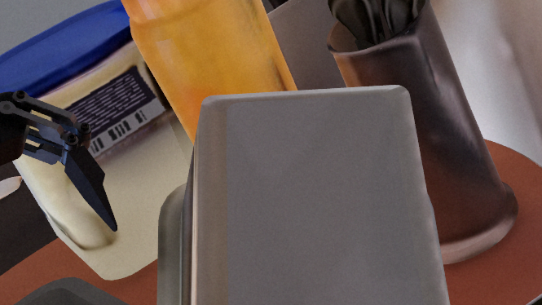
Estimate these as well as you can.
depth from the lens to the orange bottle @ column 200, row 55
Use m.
0.615 m

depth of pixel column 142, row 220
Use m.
0.886 m

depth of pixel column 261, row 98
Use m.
0.243 m

